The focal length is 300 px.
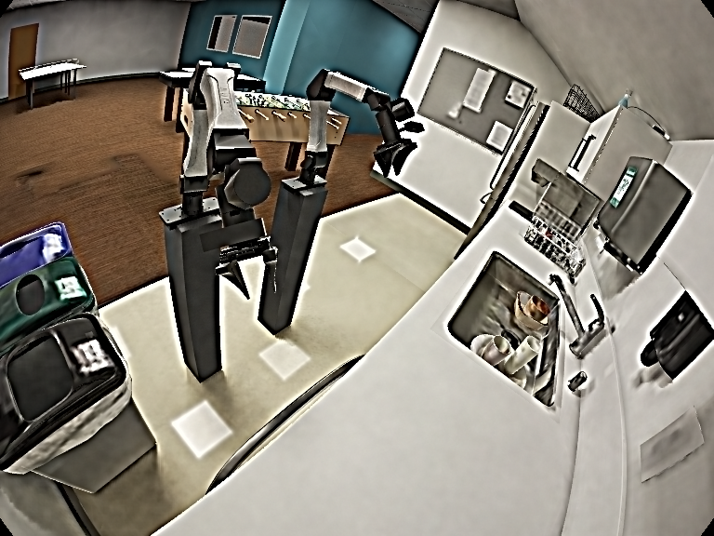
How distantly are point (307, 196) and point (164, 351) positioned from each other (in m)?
1.064

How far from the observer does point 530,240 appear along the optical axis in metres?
1.622

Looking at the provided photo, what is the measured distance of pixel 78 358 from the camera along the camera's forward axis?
19.82 inches

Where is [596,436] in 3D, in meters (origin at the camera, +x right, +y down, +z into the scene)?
(0.608, 0.429, 0.504)

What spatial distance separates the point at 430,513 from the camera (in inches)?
15.01

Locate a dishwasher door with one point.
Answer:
[304,398]

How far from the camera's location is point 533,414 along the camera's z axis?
610 mm

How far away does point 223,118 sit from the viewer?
431 mm

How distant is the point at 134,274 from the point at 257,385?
1.078 meters

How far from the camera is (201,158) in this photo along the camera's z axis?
646mm

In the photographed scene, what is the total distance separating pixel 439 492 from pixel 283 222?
1.094m

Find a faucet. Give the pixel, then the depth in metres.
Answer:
[578, 346], 0.846 metres

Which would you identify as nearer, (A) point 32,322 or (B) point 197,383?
(A) point 32,322

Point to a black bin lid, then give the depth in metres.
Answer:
(84, 333), 0.569 metres

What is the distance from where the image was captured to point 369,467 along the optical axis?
42.9 cm

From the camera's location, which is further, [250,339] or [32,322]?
[250,339]

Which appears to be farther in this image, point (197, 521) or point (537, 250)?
point (537, 250)

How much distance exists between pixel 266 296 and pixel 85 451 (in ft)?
3.676

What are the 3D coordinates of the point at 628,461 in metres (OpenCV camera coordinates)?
(0.582, 0.414, 0.357)

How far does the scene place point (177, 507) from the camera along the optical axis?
757mm
